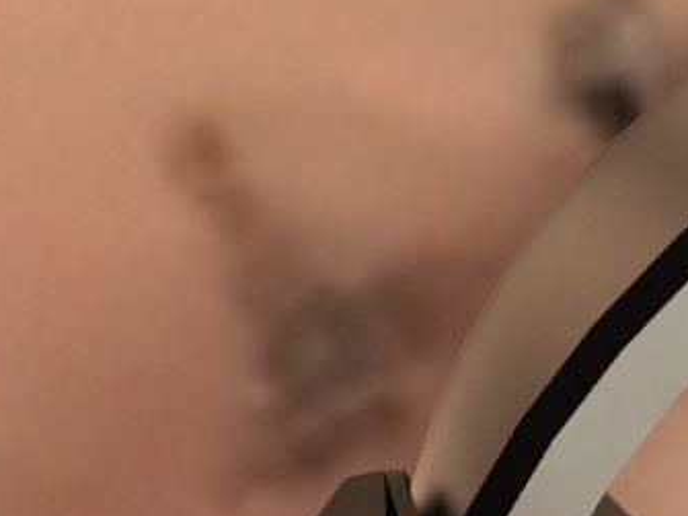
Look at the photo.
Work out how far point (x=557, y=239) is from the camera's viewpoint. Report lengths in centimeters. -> approximately 7.8 centimeters
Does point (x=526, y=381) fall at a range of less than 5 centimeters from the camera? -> no
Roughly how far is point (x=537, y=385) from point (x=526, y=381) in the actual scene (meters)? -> approximately 0.002 meters
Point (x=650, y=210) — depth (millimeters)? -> approximately 64 millimeters
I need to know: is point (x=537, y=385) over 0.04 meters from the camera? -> yes
